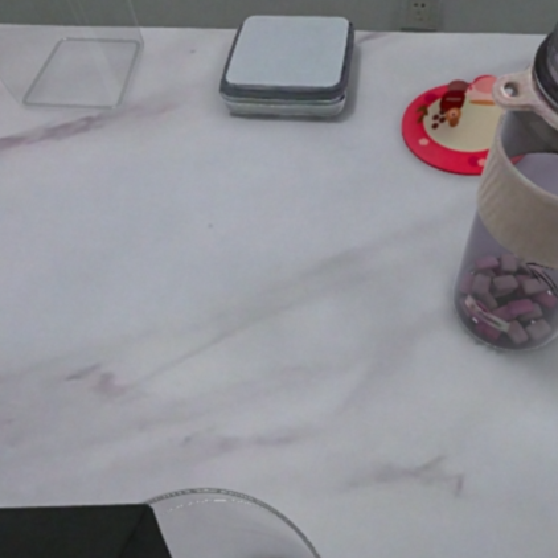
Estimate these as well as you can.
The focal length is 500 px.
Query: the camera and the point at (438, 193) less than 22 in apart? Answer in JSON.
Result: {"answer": true}
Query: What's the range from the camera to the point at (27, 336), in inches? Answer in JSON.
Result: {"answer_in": 14.8}
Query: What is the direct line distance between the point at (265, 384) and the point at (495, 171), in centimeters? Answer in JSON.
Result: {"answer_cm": 19.3}
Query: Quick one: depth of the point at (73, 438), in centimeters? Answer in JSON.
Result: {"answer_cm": 33.0}
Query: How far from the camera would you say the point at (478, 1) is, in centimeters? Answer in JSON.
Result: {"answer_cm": 115.4}
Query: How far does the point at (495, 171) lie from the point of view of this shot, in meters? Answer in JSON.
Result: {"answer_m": 0.224}
